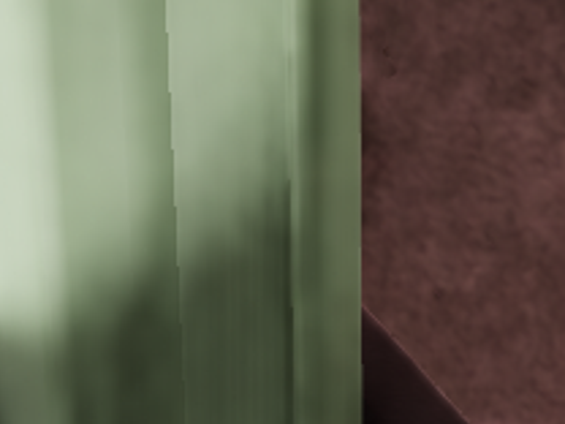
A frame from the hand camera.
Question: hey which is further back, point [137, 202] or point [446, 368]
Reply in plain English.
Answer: Point [446, 368].

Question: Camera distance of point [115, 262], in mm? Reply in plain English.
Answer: Its depth is about 86 millimeters.

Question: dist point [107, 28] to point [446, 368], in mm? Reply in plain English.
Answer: Somewhere around 127 millimeters.

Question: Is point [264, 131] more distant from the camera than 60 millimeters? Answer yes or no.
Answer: yes

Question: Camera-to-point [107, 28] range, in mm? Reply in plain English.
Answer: 82 millimeters from the camera.

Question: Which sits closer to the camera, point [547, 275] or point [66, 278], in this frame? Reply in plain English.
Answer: Point [66, 278], by the look of it.

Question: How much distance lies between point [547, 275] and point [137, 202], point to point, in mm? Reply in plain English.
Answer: About 111 millimeters.

